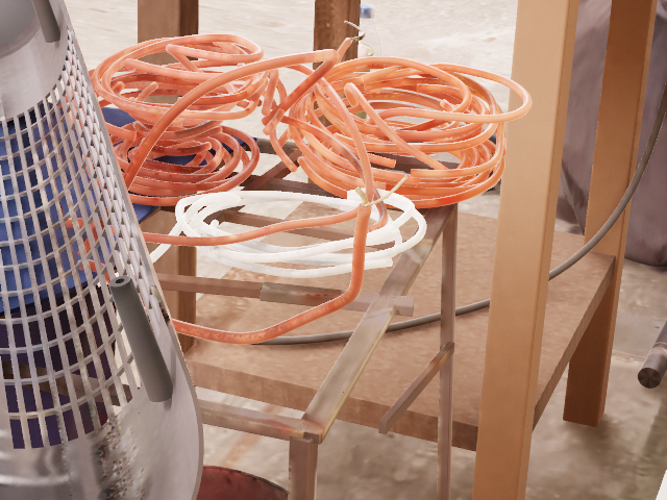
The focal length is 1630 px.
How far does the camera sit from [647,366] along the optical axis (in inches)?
70.70

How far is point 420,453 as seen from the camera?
1659mm

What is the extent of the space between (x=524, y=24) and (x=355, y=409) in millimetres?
369

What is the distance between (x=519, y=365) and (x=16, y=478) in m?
0.69

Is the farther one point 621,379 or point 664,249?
point 664,249

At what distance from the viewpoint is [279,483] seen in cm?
159.7

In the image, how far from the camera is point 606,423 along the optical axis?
68.08 inches

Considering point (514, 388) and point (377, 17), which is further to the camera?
point (377, 17)

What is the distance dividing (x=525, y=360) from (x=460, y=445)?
103mm

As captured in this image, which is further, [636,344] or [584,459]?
[636,344]

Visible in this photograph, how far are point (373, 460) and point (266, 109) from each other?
0.78m

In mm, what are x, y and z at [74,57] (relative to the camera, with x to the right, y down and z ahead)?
(-152, -113, 956)

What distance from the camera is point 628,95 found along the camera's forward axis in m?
1.57

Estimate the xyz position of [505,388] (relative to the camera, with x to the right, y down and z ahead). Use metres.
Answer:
(0.137, 0.110, 1.296)

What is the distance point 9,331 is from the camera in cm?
76.1

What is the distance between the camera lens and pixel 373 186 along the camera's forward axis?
85.3cm

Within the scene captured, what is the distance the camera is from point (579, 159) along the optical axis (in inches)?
83.61

